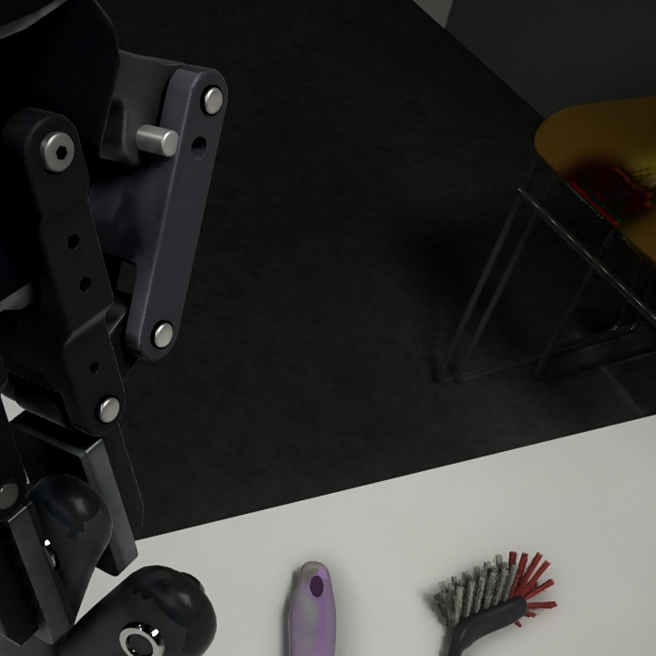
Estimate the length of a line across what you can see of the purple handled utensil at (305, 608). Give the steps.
True span ≈ 2.8 cm
Endpoints: (289, 608), (335, 608)
Span in the image = 335 - 289 = 46 px
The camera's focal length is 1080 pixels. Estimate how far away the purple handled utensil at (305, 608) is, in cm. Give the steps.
Depth = focal length × true span / span in the image = 1080 × 2.8 / 46 = 65.7 cm
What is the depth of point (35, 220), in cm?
17.9
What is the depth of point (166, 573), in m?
0.211
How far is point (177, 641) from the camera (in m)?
0.210
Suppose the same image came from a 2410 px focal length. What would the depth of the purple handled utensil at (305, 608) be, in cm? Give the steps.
Depth = focal length × true span / span in the image = 2410 × 2.8 / 46 = 146.7 cm
